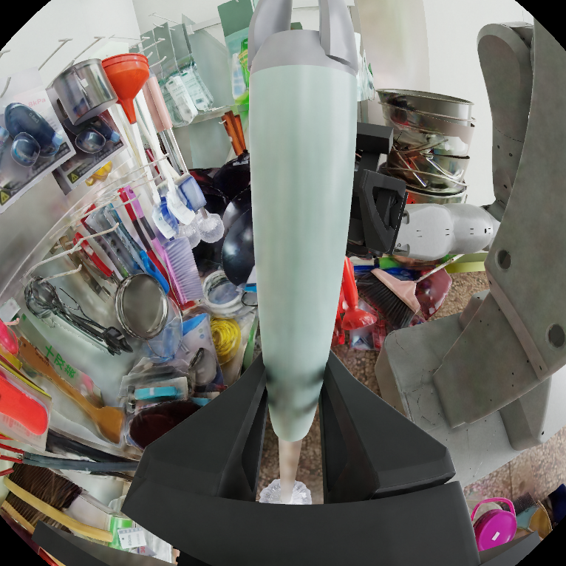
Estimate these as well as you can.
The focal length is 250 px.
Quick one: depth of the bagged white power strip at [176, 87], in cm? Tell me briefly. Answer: Roughly 61.1 cm.
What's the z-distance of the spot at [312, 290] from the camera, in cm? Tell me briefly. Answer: Its depth is about 6.4 cm.
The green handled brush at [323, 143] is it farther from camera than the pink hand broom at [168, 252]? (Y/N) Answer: N
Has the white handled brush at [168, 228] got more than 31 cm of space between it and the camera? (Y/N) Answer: Y
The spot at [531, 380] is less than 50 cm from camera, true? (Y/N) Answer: Y
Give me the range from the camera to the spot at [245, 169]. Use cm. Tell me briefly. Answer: 100.4 cm.
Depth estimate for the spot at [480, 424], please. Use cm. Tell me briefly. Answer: That's 44.1 cm.
